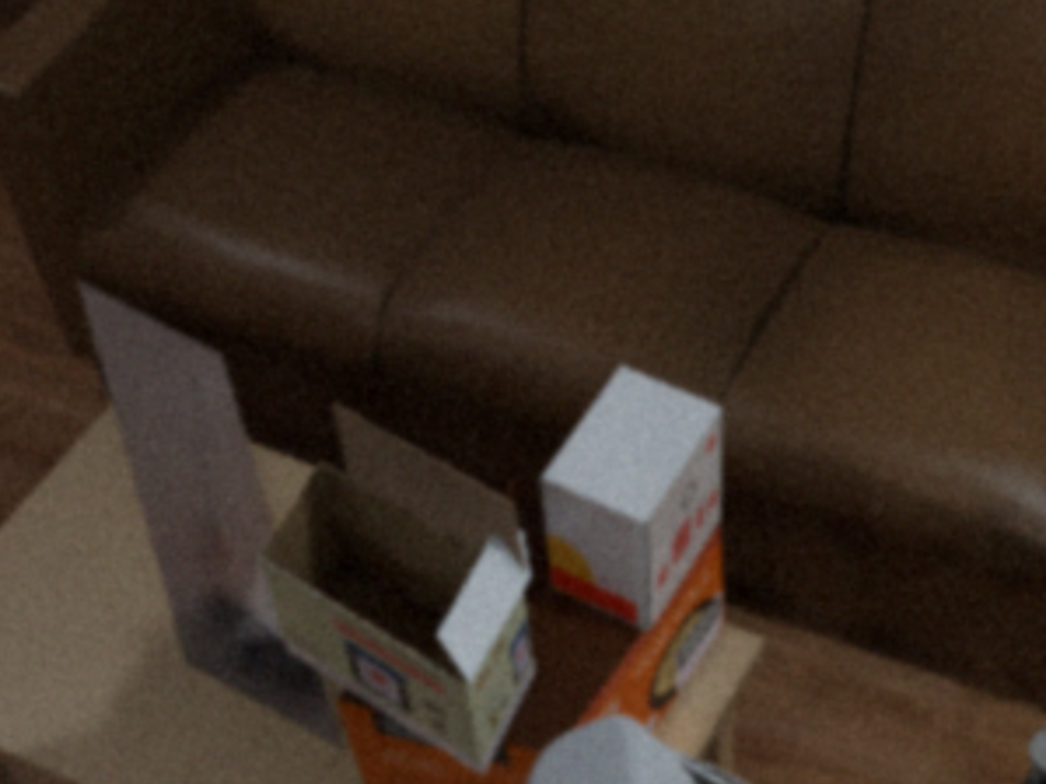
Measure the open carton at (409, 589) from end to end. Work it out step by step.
Actual size ≈ 32.2 cm
Edge pixels: (283, 519), (531, 657)
Size in the image = √((531 - 283)² + (657 - 519)²) = 284 px
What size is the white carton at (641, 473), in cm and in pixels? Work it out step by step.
Actual size ≈ 28.0 cm
Edge pixels: (582, 601), (681, 388)
Size in the image = √((681 - 582)² + (601 - 388)²) = 235 px
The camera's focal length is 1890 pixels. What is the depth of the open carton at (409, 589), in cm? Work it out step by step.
Distance from the camera = focal length · actual size / size in the image = 1890 · 32.2 / 284 = 214.3 cm
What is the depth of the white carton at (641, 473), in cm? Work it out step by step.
Distance from the camera = focal length · actual size / size in the image = 1890 · 28.0 / 235 = 225.2 cm
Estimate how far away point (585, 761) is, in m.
1.17
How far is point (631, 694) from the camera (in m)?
2.30
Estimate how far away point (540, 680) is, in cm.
220.7
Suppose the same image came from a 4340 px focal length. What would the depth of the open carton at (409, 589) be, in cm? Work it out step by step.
Distance from the camera = focal length · actual size / size in the image = 4340 · 32.2 / 284 = 492.1 cm
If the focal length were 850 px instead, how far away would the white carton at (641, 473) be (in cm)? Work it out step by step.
Distance from the camera = focal length · actual size / size in the image = 850 · 28.0 / 235 = 101.3 cm
